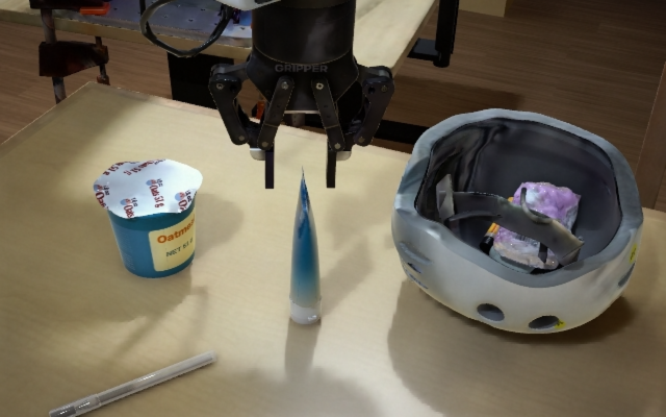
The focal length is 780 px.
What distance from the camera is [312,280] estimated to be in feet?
2.203

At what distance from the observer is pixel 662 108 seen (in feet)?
3.239

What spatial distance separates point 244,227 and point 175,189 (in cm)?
11.5

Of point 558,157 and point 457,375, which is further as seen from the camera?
point 558,157

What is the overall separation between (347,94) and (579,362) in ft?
5.447

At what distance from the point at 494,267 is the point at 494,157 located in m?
0.214

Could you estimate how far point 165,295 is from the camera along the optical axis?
73.9 cm

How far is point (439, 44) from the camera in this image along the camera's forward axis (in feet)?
3.622

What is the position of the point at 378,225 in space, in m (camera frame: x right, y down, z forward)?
(0.048, 0.018, 0.831)

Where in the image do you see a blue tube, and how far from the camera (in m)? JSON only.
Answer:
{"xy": [303, 245], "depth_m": 0.640}

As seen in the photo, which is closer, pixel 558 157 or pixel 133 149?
pixel 558 157

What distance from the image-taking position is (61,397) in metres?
0.639

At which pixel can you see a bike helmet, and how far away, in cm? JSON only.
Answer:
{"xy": [475, 186], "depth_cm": 79.6}

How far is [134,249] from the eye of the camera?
0.734 metres

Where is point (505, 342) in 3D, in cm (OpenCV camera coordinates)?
(15.5, 12.0, 69.9)

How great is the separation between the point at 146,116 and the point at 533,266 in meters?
0.552

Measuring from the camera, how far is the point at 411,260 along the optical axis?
660 millimetres

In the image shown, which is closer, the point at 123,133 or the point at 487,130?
the point at 487,130

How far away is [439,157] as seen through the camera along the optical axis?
2.460ft
